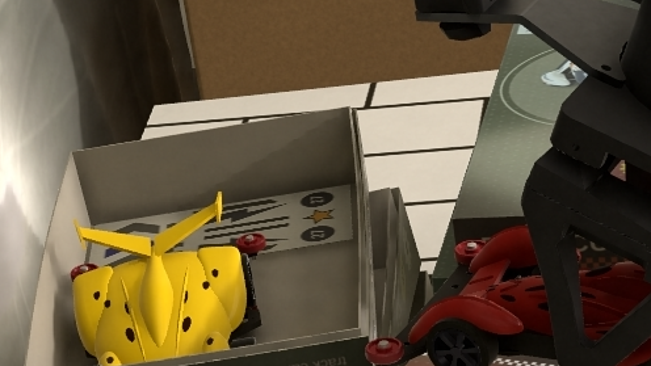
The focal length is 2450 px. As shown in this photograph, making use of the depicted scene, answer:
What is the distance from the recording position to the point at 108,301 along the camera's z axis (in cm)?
105.0

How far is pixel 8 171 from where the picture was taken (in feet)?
5.221

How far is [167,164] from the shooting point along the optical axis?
1178 millimetres

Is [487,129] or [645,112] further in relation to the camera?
[487,129]

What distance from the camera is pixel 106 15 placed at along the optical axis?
181.7 centimetres

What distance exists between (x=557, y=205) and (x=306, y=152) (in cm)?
40.9

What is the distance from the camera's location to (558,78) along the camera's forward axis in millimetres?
1080

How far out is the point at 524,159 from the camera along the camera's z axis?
1.008 m

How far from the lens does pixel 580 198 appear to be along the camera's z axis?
2.531 ft

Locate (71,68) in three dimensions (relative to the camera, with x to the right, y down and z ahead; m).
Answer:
(-0.177, -0.080, 1.706)

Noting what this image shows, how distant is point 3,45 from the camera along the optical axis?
5.225 ft

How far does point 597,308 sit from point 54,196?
0.884m

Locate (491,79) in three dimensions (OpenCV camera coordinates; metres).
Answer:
(0.101, -0.063, 1.500)

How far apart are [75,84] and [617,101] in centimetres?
97.1

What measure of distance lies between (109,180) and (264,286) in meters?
0.122

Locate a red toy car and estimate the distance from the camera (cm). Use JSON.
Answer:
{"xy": [481, 305], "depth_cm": 84.2}
